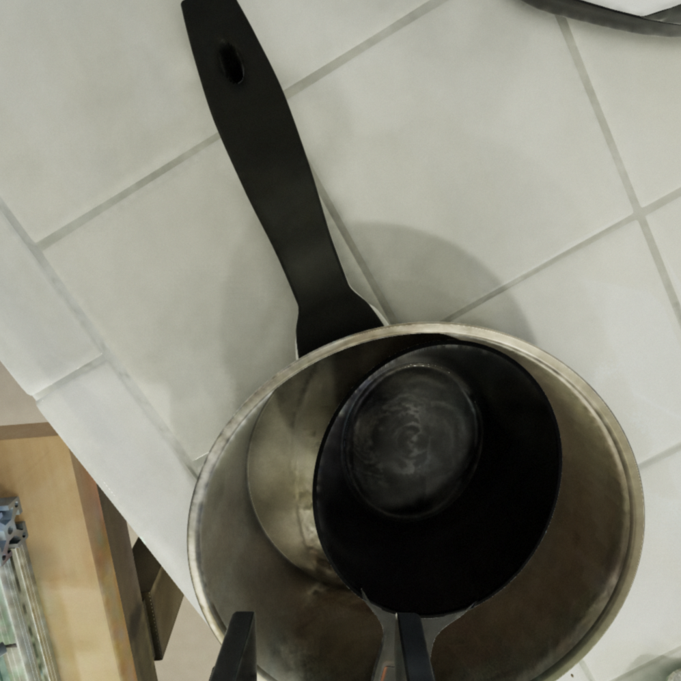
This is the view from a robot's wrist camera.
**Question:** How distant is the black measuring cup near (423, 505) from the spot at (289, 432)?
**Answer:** about 2.7 in

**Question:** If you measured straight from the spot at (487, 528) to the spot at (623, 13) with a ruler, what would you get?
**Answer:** about 7.8 in

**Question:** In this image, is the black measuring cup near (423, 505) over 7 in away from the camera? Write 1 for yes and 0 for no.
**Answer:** 1

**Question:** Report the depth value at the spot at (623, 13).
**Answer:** about 7.1 in

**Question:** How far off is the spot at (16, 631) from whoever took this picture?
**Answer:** about 15.6 in

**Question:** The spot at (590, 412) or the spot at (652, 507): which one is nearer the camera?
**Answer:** the spot at (590, 412)

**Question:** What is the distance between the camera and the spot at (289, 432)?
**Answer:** about 8.9 in

